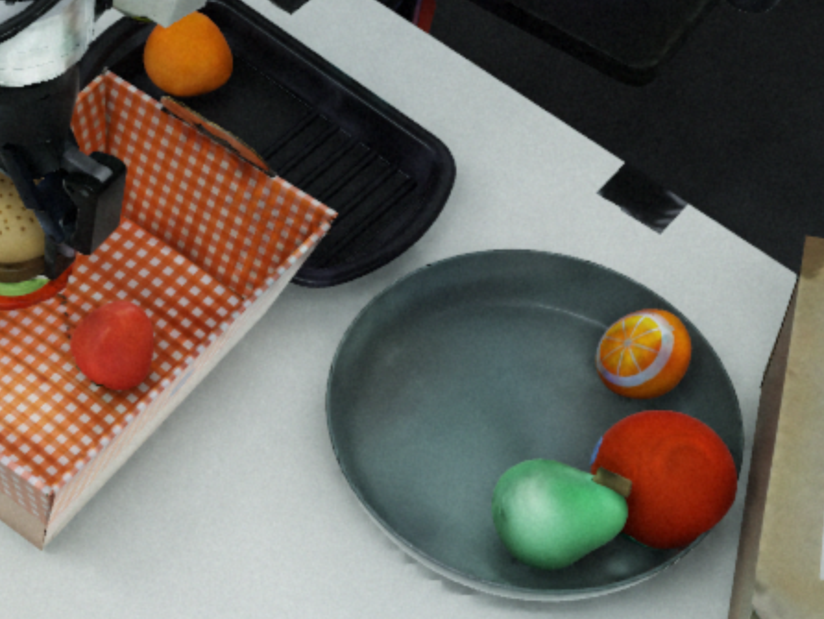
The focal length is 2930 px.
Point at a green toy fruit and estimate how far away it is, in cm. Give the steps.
Location: (564, 514)
Edge pixels: (491, 506), (622, 526)
Size in pixels = sqrt((622 - 491)**2 + (526 - 506)**2) = 133 px
True size ~ 7.4 cm
Depth = focal length * true size / size in pixels = 2930 * 7.4 / 133 = 163.0 cm
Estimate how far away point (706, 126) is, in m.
2.932
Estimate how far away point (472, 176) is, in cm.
188.6
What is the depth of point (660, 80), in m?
2.967
